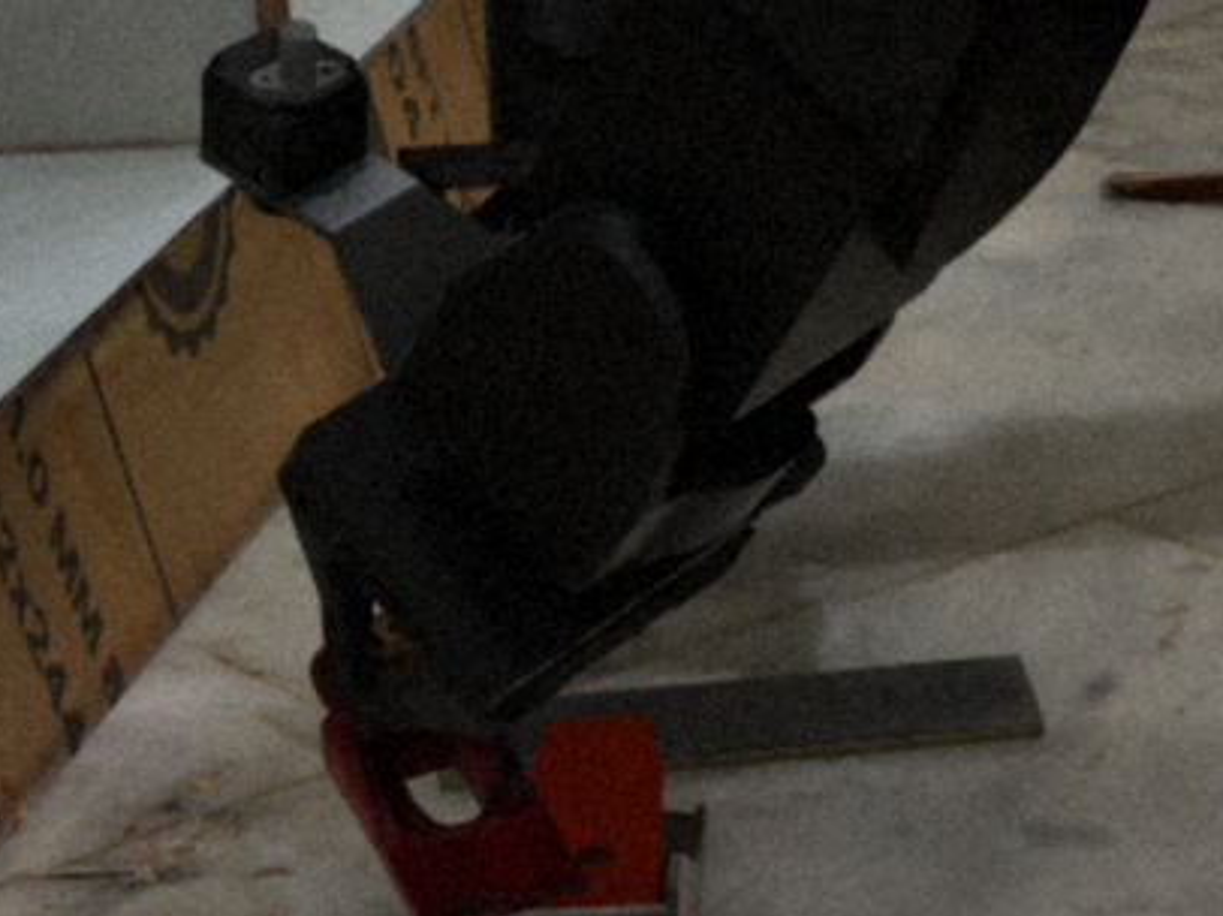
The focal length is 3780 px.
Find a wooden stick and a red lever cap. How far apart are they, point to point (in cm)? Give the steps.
Wooden stick: pixel (1146, 182), depth ≈ 152.2 cm
Red lever cap: pixel (519, 833), depth ≈ 81.0 cm
Gap across the image ≈ 30.6 cm
Depth gap = 152.2 − 81.0 = 71.2 cm
Total distance = √(gap across the image² + depth gap²) = √(30.6² + 71.2²) = 77.5 cm
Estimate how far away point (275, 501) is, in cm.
125.2
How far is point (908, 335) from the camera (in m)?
1.383
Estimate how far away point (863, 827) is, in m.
0.986
